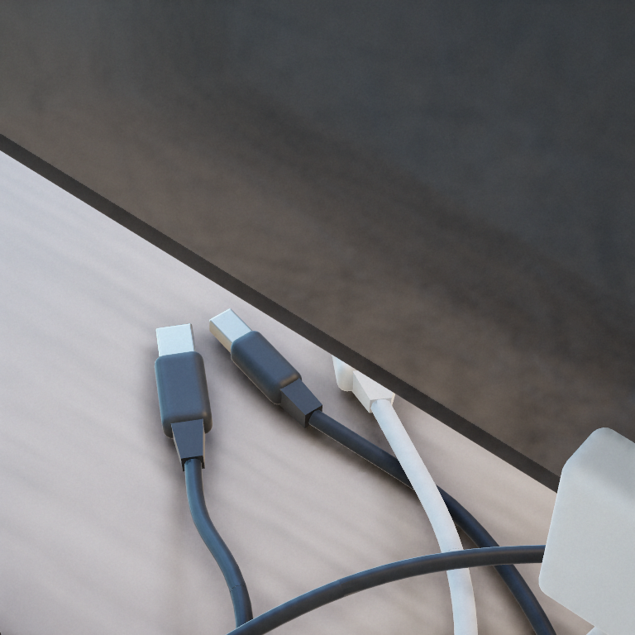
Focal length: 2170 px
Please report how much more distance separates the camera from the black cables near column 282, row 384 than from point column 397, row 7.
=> The offset in depth of the black cables near column 282, row 384 relative to point column 397, row 7 is 0.233m.
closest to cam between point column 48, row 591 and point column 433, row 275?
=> Looking at point column 48, row 591 and point column 433, row 275, the camera sits closer to point column 433, row 275.
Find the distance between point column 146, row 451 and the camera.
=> The depth at point column 146, row 451 is 0.515m.
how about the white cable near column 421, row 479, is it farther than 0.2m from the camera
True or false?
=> True
